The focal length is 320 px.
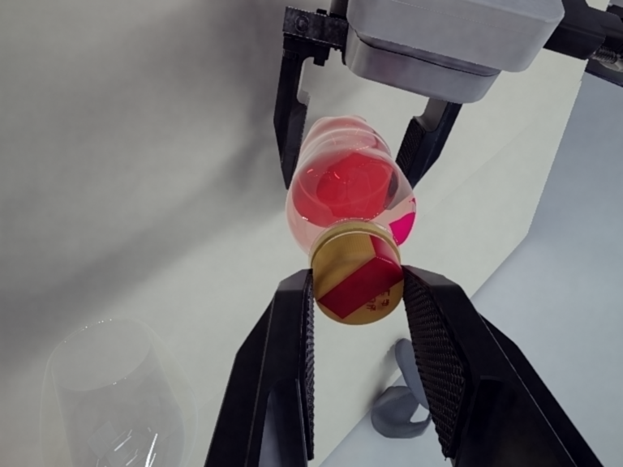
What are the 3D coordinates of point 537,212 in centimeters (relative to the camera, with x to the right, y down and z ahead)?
(64.9, -5.9, 92.0)

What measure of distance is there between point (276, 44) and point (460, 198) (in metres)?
0.36

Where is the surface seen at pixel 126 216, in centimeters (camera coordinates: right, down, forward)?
(-10.1, -0.9, 17.5)

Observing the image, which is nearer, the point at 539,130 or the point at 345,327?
the point at 345,327

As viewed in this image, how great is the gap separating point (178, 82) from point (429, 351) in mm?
167

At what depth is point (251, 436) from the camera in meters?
0.05

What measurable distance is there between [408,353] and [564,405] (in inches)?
13.06

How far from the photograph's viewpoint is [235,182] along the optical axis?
21.0 centimetres

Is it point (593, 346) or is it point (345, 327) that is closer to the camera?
point (345, 327)

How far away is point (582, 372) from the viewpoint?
61.5 cm

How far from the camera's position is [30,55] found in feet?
0.41

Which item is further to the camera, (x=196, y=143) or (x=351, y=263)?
(x=196, y=143)

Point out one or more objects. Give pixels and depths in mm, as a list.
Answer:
- yellow bottle cap [340,292]: 99 mm

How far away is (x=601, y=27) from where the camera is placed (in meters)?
0.08

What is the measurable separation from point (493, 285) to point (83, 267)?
33.11 inches

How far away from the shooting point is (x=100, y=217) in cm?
16.7

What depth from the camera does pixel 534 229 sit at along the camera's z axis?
88.1cm

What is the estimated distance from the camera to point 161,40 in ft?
0.49
